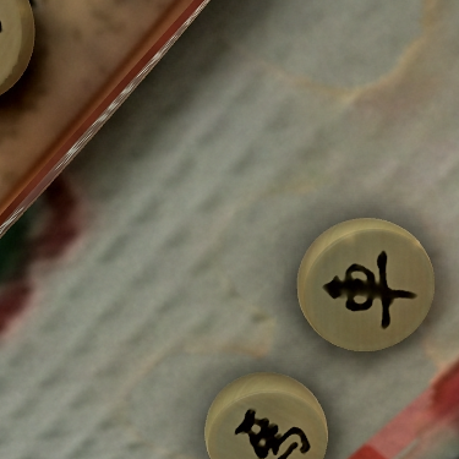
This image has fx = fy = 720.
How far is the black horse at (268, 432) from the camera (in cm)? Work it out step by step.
True span ≈ 2.6 cm
Endpoints: (204, 432), (328, 432)
Apparent span = 328 − 204 = 124 px
Distance from the camera = focal length × true span / apparent span = 720 × 2.6 / 124 = 15.1 cm
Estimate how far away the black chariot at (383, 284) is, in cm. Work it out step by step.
True span ≈ 2.6 cm
Endpoints: (297, 284), (434, 284)
Apparent span = 434 − 297 = 137 px
Distance from the camera = focal length × true span / apparent span = 720 × 2.6 / 137 = 13.7 cm
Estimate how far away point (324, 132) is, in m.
0.140
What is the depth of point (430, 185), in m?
0.143
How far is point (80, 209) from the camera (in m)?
0.147
